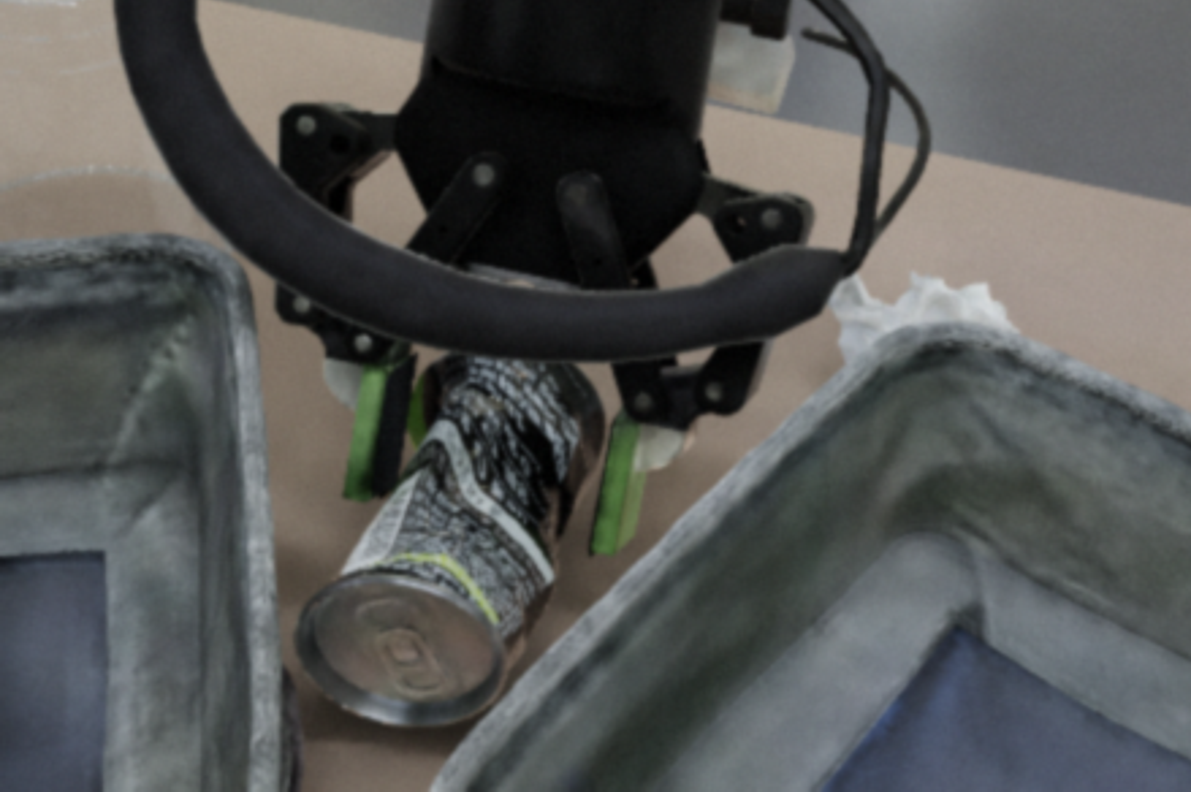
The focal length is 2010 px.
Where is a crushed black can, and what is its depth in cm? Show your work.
Position in the image: (486, 554)
Edges: (388, 499), (555, 584)
Span in pixels = sqrt((555 - 388)**2 + (584 - 499)**2) = 187 px
Actual span ~ 4.8 cm
Distance from the camera = focal length * actual span / span in pixels = 2010 * 4.8 / 187 = 51.6 cm
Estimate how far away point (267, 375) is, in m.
0.622
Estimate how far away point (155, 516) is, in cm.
54.4
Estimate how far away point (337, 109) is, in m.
0.540
